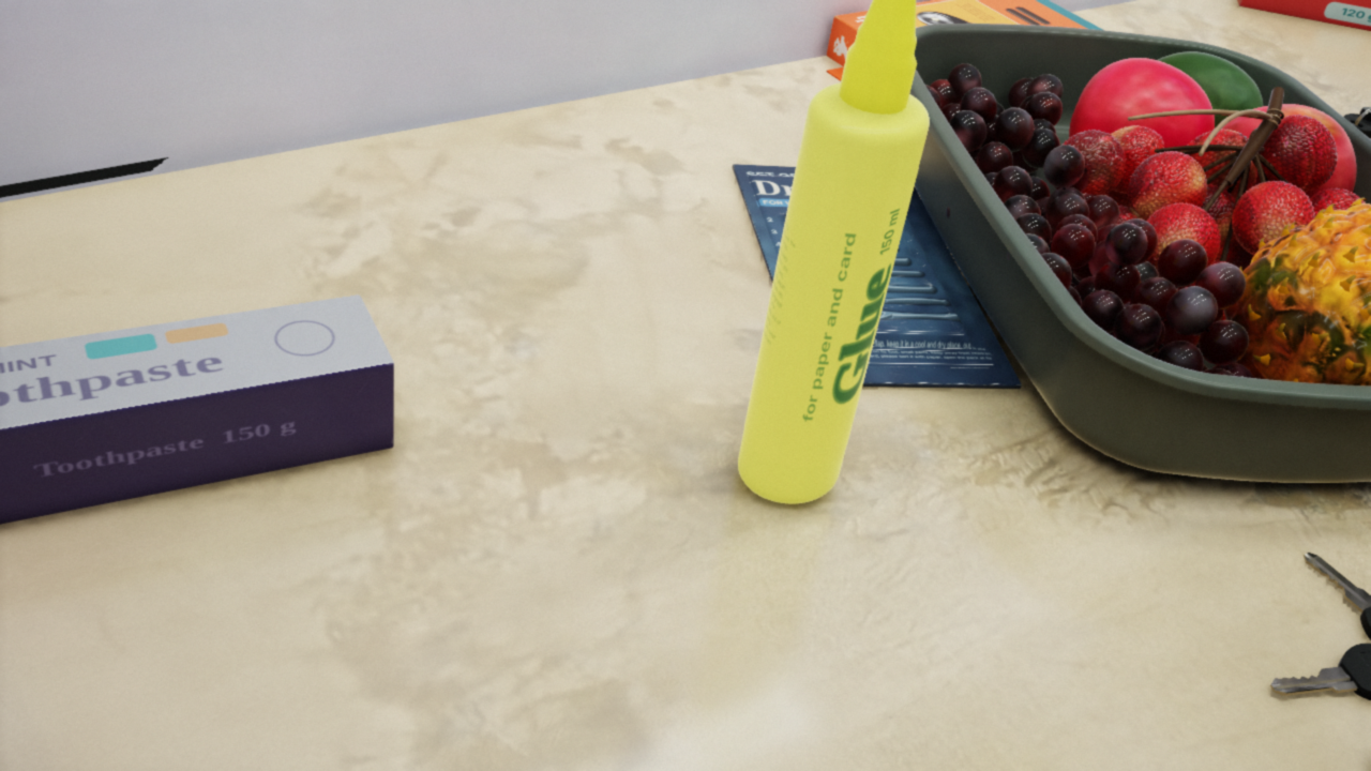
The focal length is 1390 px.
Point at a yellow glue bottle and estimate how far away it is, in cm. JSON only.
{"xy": [810, 417], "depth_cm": 52.7}
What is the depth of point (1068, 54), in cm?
83.5
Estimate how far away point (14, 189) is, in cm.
66.1
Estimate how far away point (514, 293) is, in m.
0.652
